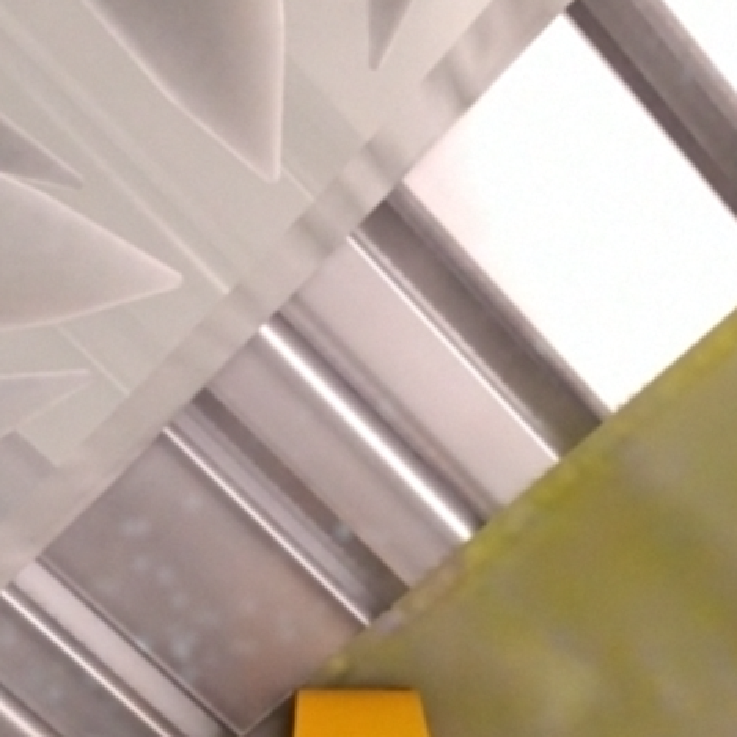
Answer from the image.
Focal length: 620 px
<question>Estimate the distance from the camera to the point at (640, 648). I need it in mm. Answer in JSON.</question>
<answer>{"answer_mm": 102}</answer>
<question>How far off is the point at (46, 637) from whoever took this picture? I need it in mm. Answer in JSON.</question>
<answer>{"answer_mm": 95}</answer>
<question>The point at (586, 205) and the point at (568, 621): distance? I need it in mm. Answer in JSON.</question>
<answer>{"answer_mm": 64}</answer>
<question>how far away is the point at (690, 594) from the camera in this shot
I need it in mm. Answer in JSON.</question>
<answer>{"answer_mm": 101}</answer>
<question>Any idea how far the point at (421, 228) is from the point at (640, 648)? I need it in mm. Answer in JSON.</question>
<answer>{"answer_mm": 77}</answer>
